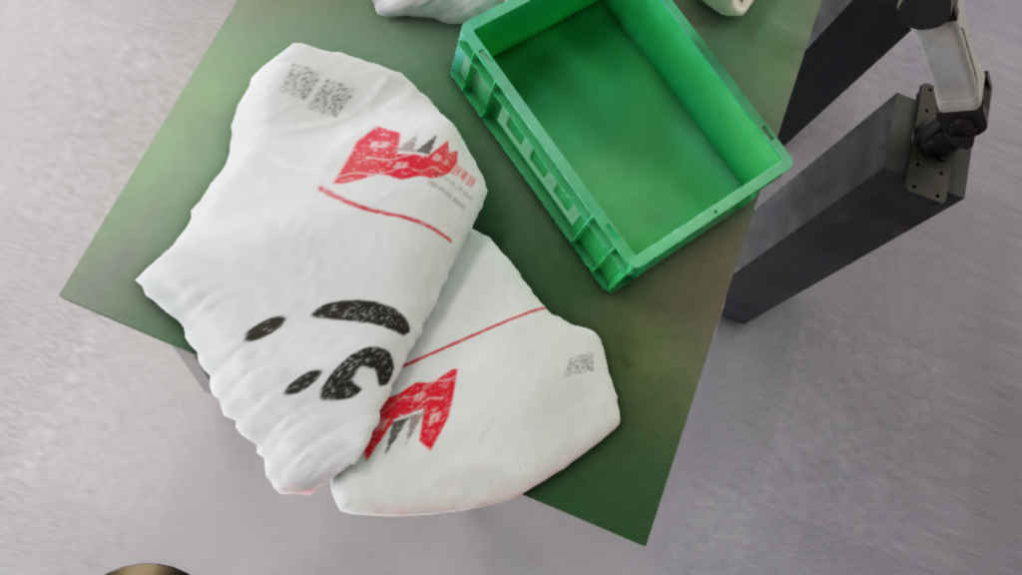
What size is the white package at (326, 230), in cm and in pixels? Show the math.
Physical size ≈ 49.1 cm
Opposite edges: (222, 412), (412, 83)
Size in the image = √((412 − 222)² + (412 − 83)²) = 380 px
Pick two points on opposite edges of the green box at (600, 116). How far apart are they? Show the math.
Physical size ≈ 31.1 cm
Opposite edges: (521, 173), (704, 42)
Size in the image = √((704 − 521)² + (173 − 42)²) = 225 px
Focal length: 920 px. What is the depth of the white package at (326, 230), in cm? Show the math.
Distance from the camera = focal length × physical size / size in the image = 920 × 49.1 / 380 = 118.9 cm
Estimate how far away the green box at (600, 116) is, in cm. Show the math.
Distance from the camera = focal length × physical size / size in the image = 920 × 31.1 / 225 = 127.2 cm
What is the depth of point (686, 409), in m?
1.243
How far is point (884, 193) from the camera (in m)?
1.485
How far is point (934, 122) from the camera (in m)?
1.397
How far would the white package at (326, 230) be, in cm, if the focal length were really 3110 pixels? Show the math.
Distance from the camera = focal length × physical size / size in the image = 3110 × 49.1 / 380 = 401.8 cm
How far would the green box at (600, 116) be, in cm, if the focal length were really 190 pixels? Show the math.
Distance from the camera = focal length × physical size / size in the image = 190 × 31.1 / 225 = 26.3 cm
